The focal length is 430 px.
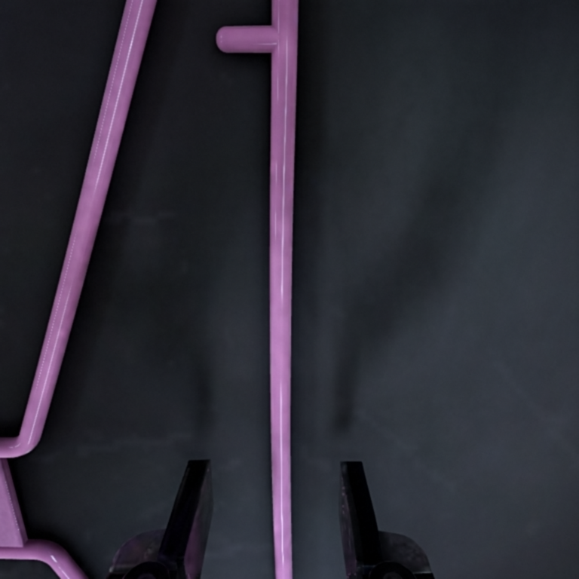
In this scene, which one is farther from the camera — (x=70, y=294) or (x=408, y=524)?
(x=408, y=524)

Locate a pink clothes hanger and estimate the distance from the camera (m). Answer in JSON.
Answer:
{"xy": [135, 19], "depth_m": 0.110}

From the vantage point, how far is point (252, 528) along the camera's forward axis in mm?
177

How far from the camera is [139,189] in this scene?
13.1 centimetres

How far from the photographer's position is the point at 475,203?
133mm

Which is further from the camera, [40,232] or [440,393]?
[440,393]

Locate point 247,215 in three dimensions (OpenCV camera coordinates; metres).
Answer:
(-0.013, -0.023, 0.134)

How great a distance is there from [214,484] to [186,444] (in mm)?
21

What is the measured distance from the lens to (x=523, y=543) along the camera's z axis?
181mm

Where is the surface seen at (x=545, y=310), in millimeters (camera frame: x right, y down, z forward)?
(86, 7, 145)

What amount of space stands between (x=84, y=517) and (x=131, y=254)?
0.114 m

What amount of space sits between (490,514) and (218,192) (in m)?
0.164

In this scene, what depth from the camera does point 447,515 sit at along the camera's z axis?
176 millimetres

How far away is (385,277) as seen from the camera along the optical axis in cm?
14.1

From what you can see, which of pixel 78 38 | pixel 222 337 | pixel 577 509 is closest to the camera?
pixel 78 38

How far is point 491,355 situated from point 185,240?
111 mm

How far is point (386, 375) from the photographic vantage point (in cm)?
15.3

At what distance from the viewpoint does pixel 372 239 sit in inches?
5.37
